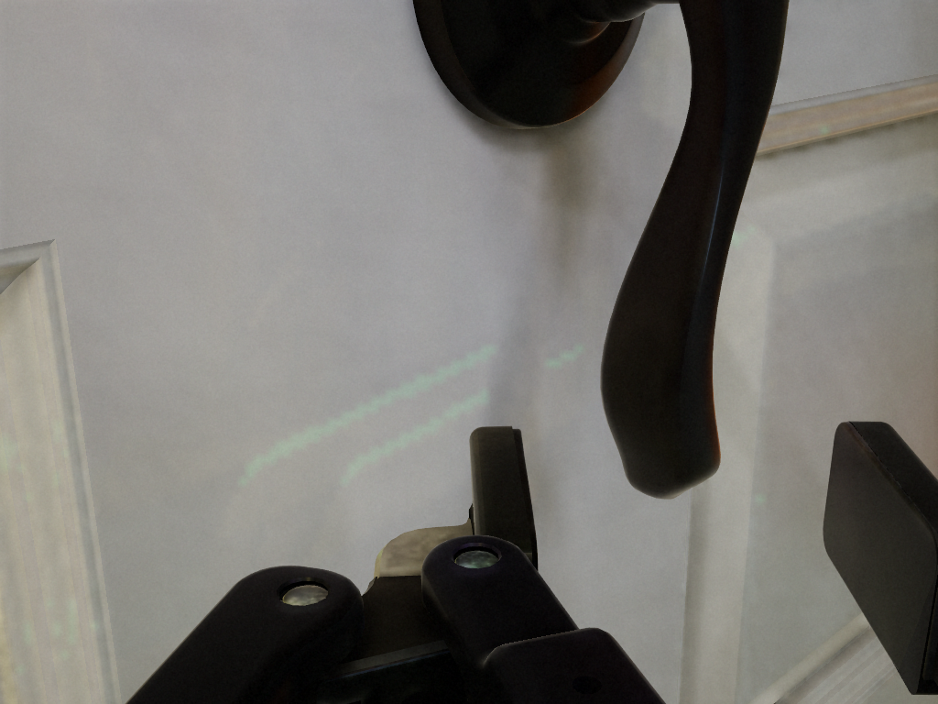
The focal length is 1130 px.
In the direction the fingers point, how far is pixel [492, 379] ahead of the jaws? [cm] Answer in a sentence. For the fingertips to be even with pixel [492, 379], the arm must advance 8.0 cm.
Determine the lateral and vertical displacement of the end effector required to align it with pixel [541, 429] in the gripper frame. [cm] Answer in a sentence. To center pixel [541, 429] on the tool axis, the gripper moves 1.4 cm to the left and 3.2 cm down.
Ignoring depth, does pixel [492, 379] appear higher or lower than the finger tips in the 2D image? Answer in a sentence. Pixel [492, 379] is higher in the 2D image.
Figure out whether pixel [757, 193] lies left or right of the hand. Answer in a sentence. With the gripper as reference, pixel [757, 193] sits to the right.
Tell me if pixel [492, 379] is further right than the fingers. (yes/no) no
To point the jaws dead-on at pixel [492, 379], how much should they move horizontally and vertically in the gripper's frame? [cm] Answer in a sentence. In the gripper's frame, pointing the fingers straight at pixel [492, 379] calls for a shift of 2.6 cm to the left and 1.5 cm down.
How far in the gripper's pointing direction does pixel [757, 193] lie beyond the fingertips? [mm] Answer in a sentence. The forward distance from the fingertips along the gripper's axis to pixel [757, 193] is 169 mm.
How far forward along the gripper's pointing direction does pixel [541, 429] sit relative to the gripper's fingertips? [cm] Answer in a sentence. Only counting the approach direction, pixel [541, 429] is forward of the fingertip plane by 9.2 cm.
